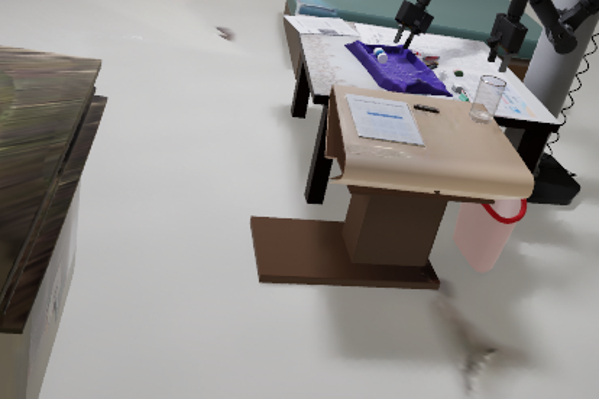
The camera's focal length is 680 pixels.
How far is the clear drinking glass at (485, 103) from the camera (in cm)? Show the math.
Real size ≈ 15.1 cm
Edges: (479, 122), (495, 76)
Size in pixels = √((495 − 479)² + (122 − 76)²) = 49 px
Depth = focal length × real size / size in pixels = 680 × 15.1 / 49 = 209.6 cm
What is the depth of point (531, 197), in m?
2.712
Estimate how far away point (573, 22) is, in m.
2.256
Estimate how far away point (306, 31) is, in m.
2.712
